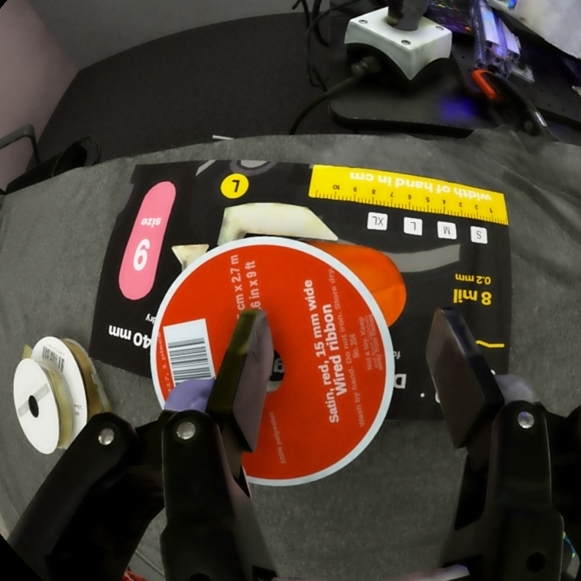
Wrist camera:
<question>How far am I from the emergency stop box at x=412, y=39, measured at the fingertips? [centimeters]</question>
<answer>24.7</answer>
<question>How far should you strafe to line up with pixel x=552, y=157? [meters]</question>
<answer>right: 0.207</answer>
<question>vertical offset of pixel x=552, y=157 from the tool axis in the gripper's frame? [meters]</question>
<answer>up: 0.054</answer>
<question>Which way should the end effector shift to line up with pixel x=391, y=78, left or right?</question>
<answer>right</answer>
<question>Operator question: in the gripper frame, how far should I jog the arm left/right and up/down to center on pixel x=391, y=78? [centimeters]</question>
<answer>right: 4.9, then up: 10.7</answer>
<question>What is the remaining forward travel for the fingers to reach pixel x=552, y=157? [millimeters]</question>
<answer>166</answer>
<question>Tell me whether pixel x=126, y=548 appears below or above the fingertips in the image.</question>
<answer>below</answer>
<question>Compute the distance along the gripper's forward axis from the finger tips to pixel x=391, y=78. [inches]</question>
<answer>8.5</answer>
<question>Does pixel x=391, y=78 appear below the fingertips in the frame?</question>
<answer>no</answer>
